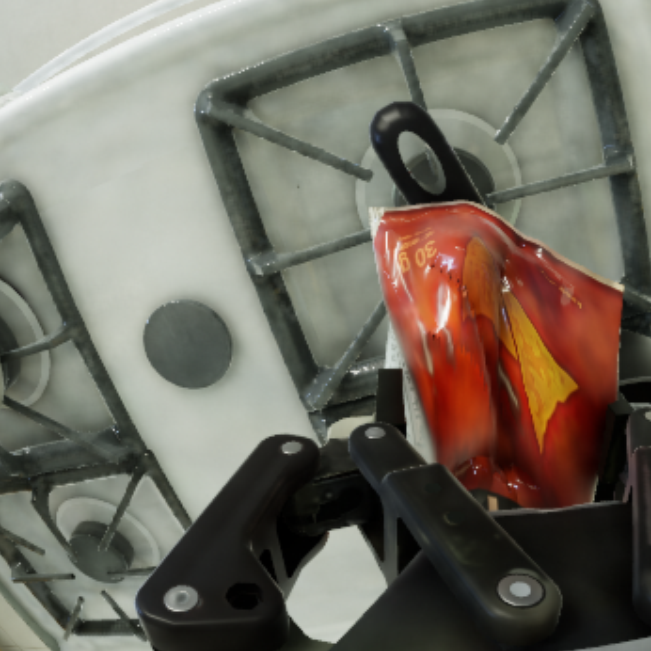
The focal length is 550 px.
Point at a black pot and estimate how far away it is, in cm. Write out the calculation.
Position in the image: (454, 190)
Edge pixels: (393, 182), (451, 146)
Apparent span = √((451 - 393)² + (182 - 146)²) = 68 px
True span ≈ 2.5 cm
Depth = focal length · true span / apparent span = 550 · 2.5 / 68 = 20.2 cm
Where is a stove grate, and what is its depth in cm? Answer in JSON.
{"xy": [320, 388], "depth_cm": 35.7}
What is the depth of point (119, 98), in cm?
30.8
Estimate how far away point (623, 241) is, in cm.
35.7
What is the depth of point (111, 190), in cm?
32.7
